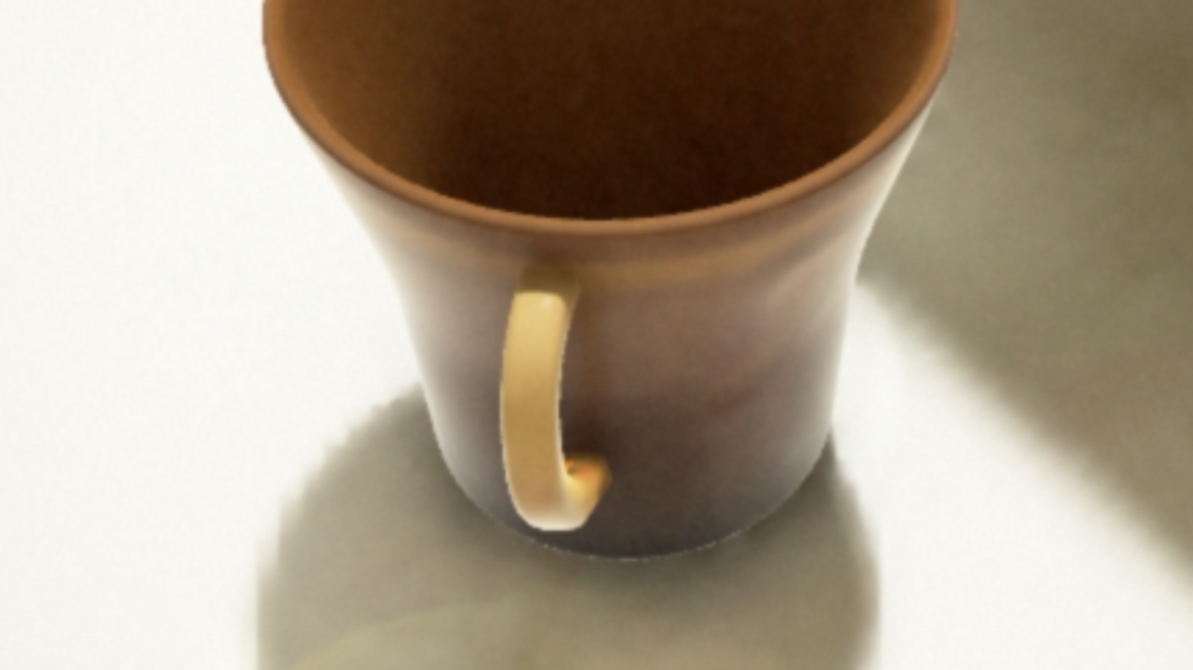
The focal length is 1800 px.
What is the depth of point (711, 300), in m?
0.22
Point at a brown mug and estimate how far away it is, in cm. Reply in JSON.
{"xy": [507, 118], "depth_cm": 28.7}
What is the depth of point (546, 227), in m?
0.20
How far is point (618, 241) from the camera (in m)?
0.20
